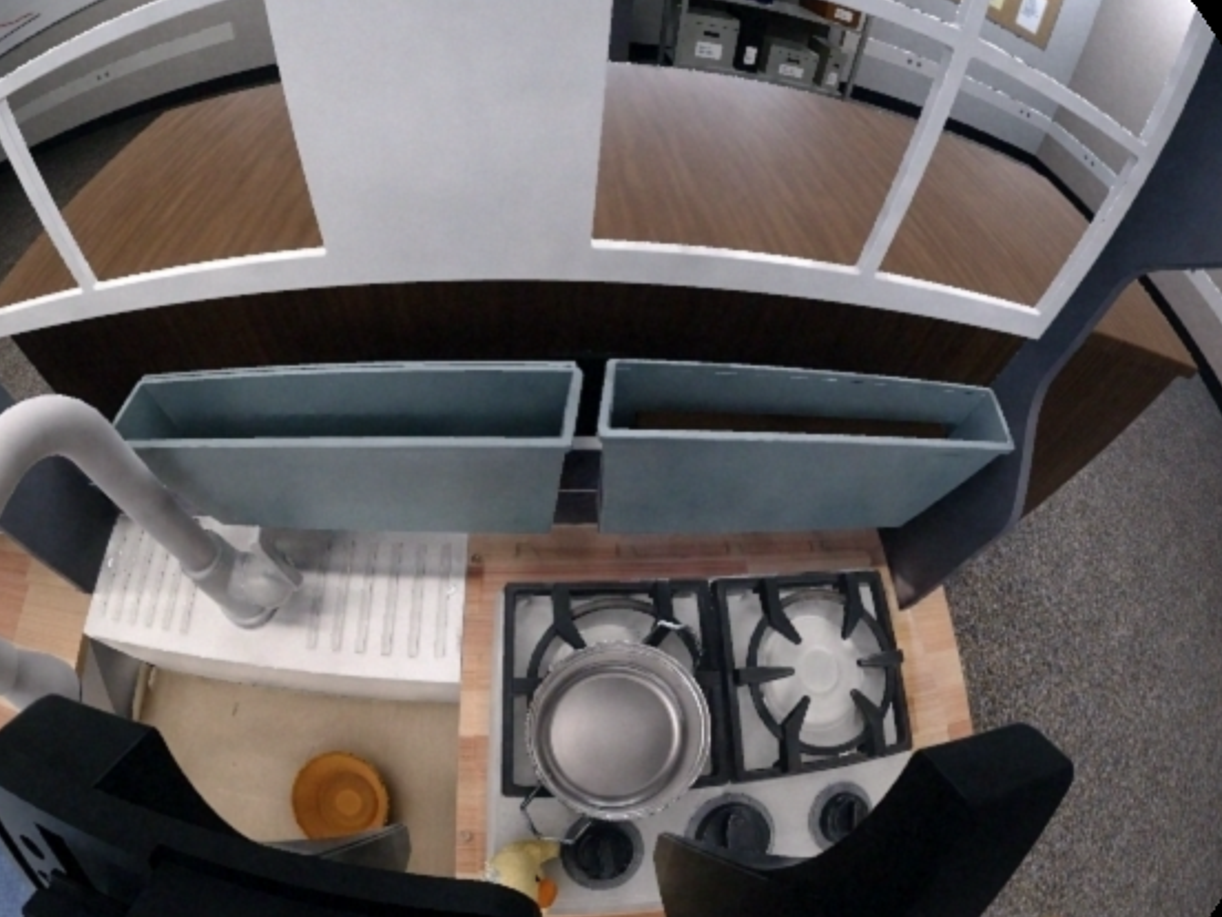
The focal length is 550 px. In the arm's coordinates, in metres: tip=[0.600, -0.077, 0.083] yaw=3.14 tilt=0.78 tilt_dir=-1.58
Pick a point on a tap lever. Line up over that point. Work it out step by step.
Tap lever: pixel (260, 583)
Where the gripper would land: (531, 811)
Gap right in the image ≈ -0.171 m
Gap up in the image ≈ 0.119 m
Image right, in the arm's axes = (cos(yaw), sin(yaw)) = (cos(3.14), sin(3.14)) = (-1.000, 0.002)
Image up, in the arm's axes = (-sin(yaw), cos(yaw)) = (-0.002, -1.000)
Move = gap right * image right + gap up * image up = -0.171 * (-1.000, 0.002) + 0.119 * (-0.002, -1.000) = (0.171, -0.119) m
New position = tip + move = (0.600, -0.077) + (0.171, -0.119) = (0.771, -0.196) m
Distance to move = sqrt(0.171^2 + (-0.119)^2) = 0.208 m
Already lined up (within 0.02 m)? 0.208 >= 0.02, so no
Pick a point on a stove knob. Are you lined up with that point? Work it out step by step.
Stove knob: pixel (603, 860)
Where the gripper would land: (531, 811)
Gap right in the image ≈ 0.040 m
Gap up in the image ≈ -0.028 m
Image right, in the arm's axes = (cos(yaw), sin(yaw)) = (cos(3.14), sin(3.14)) = (-1.000, 0.002)
Image up, in the arm's axes = (-sin(yaw), cos(yaw)) = (-0.002, -1.000)
Move = gap right * image right + gap up * image up = 0.040 * (-1.000, 0.002) + (-0.028) * (-0.002, -1.000) = (-0.040, 0.028) m
New position = tip + move = (0.600, -0.077) + (-0.040, 0.028) = (0.560, -0.049) m
Distance to move = sqrt((-0.040)^2 + 0.028^2) = 0.049 m
Lined up (within 0.02 m)? 0.049 >= 0.02, so no
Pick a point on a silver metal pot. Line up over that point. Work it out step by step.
Silver metal pot: pixel (605, 727)
Where the gripper would land: (531, 811)
Gap right in the image ≈ 0.041 m
Gap up in the image ≈ 0.051 m
Image right, in the arm's axes = (cos(yaw), sin(yaw)) = (cos(3.14), sin(3.14)) = (-1.000, 0.002)
Image up, in the arm's axes = (-sin(yaw), cos(yaw)) = (-0.002, -1.000)
Move = gap right * image right + gap up * image up = 0.041 * (-1.000, 0.002) + 0.051 * (-0.002, -1.000) = (-0.041, -0.051) m
New position = tip + move = (0.600, -0.077) + (-0.041, -0.051) = (0.559, -0.128) m
Distance to move = sqrt((-0.041)^2 + (-0.051)^2) = 0.065 m
Already lined up (within 0.02 m)? 0.065 >= 0.02, so no
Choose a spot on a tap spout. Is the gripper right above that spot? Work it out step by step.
Tap spout: pixel (54, 417)
Where the gripper would land: (531, 811)
Gap right in the image ≈ -0.197 m
Gap up in the image ≈ 0.119 m
Image right, in the arm's axes = (cos(yaw), sin(yaw)) = (cos(3.14), sin(3.14)) = (-1.000, 0.002)
Image up, in the arm's axes = (-sin(yaw), cos(yaw)) = (-0.002, -1.000)
Move = gap right * image right + gap up * image up = -0.197 * (-1.000, 0.002) + 0.119 * (-0.002, -1.000) = (0.197, -0.119) m
New position = tip + move = (0.600, -0.077) + (0.197, -0.119) = (0.797, -0.196) m
Distance to move = sqrt(0.197^2 + (-0.119)^2) = 0.230 m
Lined up (within 0.02 m)? 0.230 >= 0.02, so no
